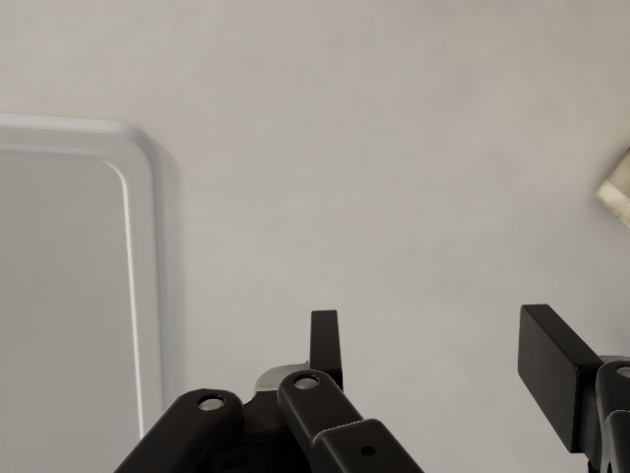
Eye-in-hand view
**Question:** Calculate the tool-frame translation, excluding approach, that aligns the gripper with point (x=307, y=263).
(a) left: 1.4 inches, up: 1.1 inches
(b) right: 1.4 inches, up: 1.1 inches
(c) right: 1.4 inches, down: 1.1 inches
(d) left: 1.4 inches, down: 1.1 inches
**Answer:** (d) left: 1.4 inches, down: 1.1 inches

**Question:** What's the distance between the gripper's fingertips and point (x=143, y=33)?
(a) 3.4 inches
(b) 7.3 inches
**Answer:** (b) 7.3 inches

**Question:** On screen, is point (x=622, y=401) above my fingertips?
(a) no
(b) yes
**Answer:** (a) no

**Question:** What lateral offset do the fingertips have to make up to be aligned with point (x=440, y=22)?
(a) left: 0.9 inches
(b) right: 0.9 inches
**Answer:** (b) right: 0.9 inches

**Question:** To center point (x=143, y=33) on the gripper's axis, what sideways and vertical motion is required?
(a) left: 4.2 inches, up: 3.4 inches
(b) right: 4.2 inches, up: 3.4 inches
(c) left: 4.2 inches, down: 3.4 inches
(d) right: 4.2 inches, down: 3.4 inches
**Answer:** (a) left: 4.2 inches, up: 3.4 inches

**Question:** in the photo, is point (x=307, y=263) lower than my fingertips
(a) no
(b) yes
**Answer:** (a) no

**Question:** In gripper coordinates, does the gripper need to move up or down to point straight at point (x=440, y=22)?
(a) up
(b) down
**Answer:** (a) up

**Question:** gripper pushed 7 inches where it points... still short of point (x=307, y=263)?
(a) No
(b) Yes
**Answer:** (a) No

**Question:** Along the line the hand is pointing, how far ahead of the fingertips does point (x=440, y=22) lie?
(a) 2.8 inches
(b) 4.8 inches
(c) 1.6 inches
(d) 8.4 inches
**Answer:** (b) 4.8 inches

